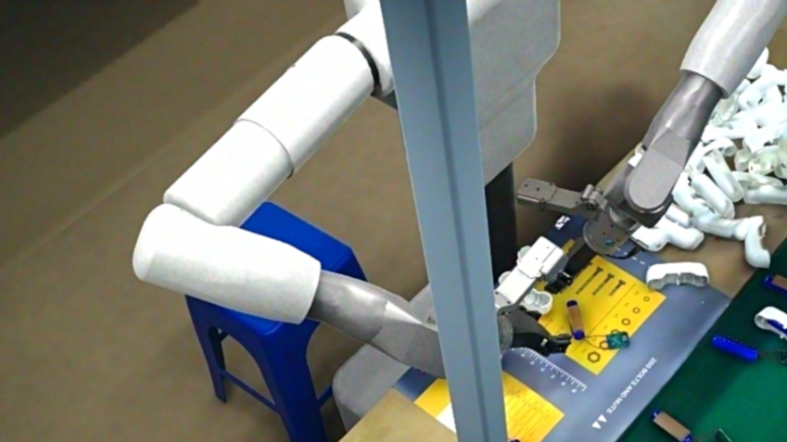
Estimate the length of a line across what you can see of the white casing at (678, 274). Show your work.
Physical size: about 9.5 cm
Edge pixels: (646, 277), (707, 273)
Apparent size = sqrt((707 - 646)^2 + (277 - 273)^2) = 61 px
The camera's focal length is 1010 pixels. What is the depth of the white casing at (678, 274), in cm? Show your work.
Depth = focal length * physical size / apparent size = 1010 * 9.5 / 61 = 157.3 cm
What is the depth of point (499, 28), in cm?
128.3
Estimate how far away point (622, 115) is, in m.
2.927
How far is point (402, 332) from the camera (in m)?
1.136
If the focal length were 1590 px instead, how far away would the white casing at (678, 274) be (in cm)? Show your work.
Depth = focal length * physical size / apparent size = 1590 * 9.5 / 61 = 247.6 cm
